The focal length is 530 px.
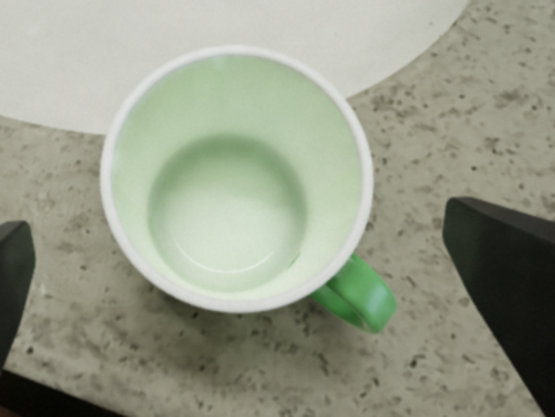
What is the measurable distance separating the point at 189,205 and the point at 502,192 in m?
0.137

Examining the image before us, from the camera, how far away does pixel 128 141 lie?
0.155m

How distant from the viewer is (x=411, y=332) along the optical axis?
0.232 meters

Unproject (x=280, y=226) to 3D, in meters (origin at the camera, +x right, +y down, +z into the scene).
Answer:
(-0.001, 0.006, 0.225)

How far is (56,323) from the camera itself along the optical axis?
21.2cm

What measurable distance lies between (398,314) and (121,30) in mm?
269

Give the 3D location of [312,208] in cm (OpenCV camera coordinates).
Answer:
(1.2, -0.1, 21.0)

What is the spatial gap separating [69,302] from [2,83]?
18.5 cm

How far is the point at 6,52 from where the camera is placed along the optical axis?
33.3 centimetres

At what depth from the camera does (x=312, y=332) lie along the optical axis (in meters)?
0.226

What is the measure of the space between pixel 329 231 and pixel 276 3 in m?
0.264

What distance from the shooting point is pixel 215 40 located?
0.370 m

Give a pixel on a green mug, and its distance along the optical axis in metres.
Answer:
(261, 170), 0.228 metres

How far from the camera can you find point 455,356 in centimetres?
23.3

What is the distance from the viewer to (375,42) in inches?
13.39
